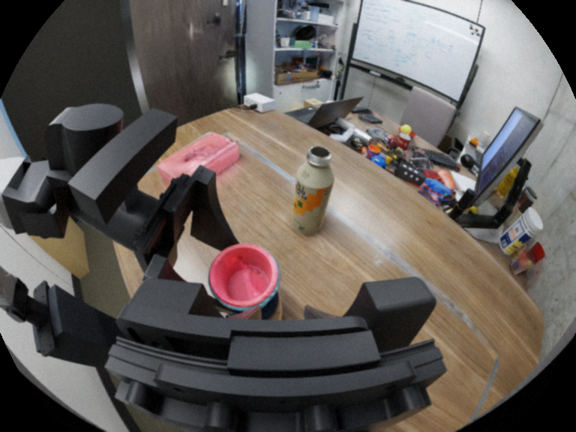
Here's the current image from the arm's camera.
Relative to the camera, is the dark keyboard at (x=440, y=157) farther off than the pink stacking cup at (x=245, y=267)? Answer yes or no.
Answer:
Yes.
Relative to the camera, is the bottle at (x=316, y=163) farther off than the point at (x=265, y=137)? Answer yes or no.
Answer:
No.
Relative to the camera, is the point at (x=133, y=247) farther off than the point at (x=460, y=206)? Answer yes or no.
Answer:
No.
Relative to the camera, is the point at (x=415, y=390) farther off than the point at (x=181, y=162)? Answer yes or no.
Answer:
No.
